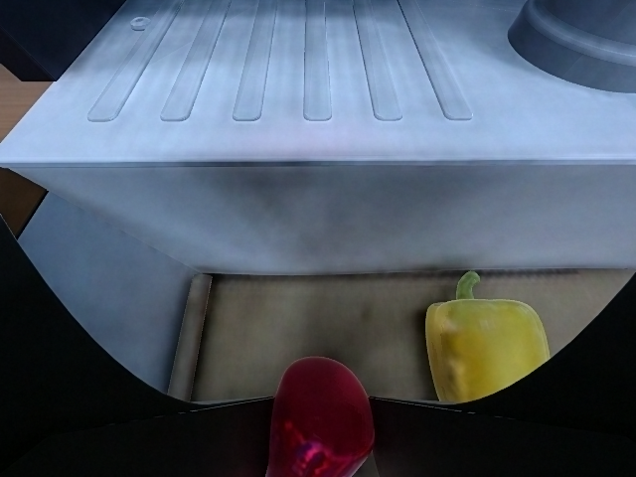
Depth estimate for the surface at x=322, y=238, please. 90 mm
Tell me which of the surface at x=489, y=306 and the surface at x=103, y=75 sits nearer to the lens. the surface at x=103, y=75
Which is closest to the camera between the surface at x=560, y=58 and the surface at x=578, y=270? the surface at x=560, y=58
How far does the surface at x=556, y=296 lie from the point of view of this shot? 130 mm
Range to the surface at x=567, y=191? 63 mm
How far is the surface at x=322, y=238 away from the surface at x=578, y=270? 177 mm
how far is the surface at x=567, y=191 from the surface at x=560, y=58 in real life 38 mm
